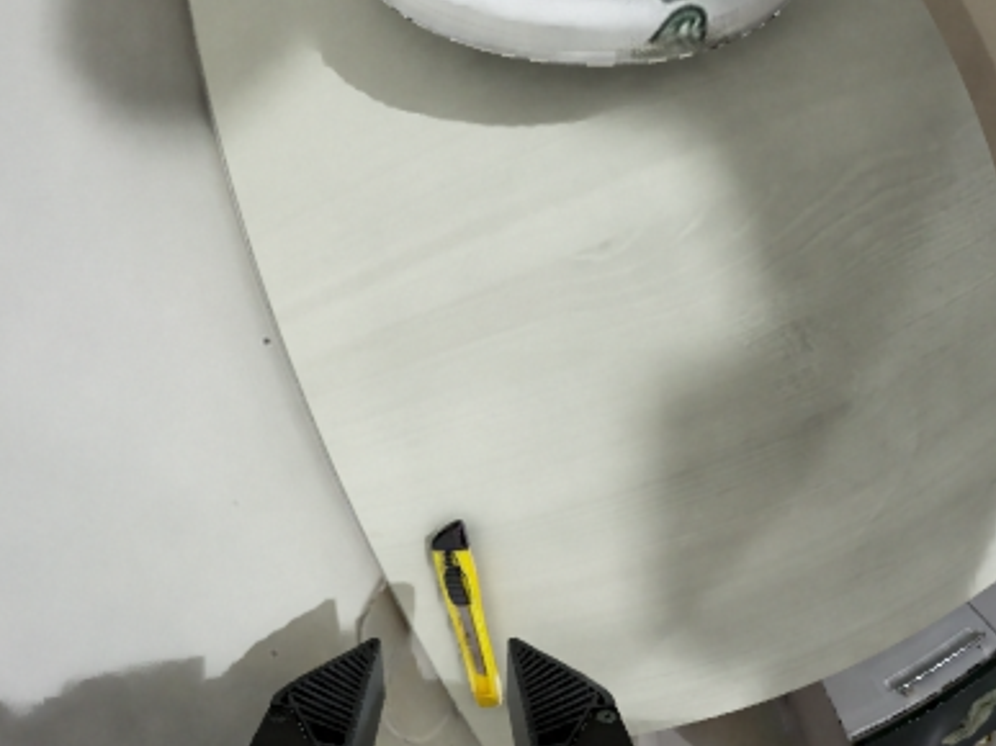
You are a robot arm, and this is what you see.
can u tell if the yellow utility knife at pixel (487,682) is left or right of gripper Right
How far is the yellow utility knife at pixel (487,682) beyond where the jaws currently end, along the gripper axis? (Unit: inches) 3.1 inches
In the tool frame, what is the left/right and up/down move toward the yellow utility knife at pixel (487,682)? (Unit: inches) Right by 0.8 inches, down by 2.8 inches
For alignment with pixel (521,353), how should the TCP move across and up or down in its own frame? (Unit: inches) Right by 1.2 inches, up by 4.3 inches
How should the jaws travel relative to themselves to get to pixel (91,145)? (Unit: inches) Left by 6.3 inches, up by 7.9 inches, forward by 0.5 inches
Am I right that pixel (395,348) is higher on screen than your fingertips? Yes
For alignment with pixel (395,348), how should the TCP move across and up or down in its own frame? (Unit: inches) Left by 0.9 inches, up by 4.4 inches
